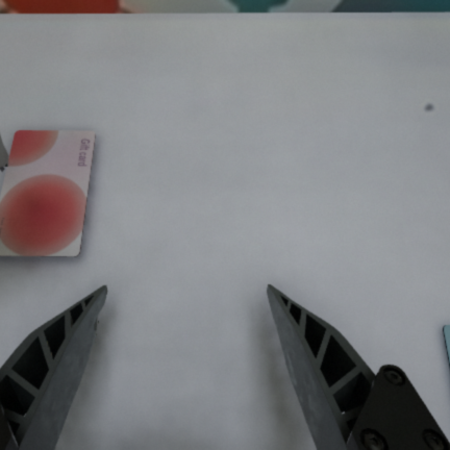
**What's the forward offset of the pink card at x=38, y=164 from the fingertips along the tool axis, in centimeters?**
8

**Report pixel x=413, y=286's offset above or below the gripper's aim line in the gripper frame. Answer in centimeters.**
2 down

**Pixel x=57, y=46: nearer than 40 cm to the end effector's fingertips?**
yes

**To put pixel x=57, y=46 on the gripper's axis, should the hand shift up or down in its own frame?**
up

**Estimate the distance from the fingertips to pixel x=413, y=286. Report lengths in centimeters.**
13

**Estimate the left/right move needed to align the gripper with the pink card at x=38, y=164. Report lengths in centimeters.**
10 to the left

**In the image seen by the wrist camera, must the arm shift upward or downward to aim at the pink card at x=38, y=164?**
up

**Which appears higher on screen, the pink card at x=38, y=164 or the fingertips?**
the pink card at x=38, y=164

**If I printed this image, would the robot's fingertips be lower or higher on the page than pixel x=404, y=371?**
higher

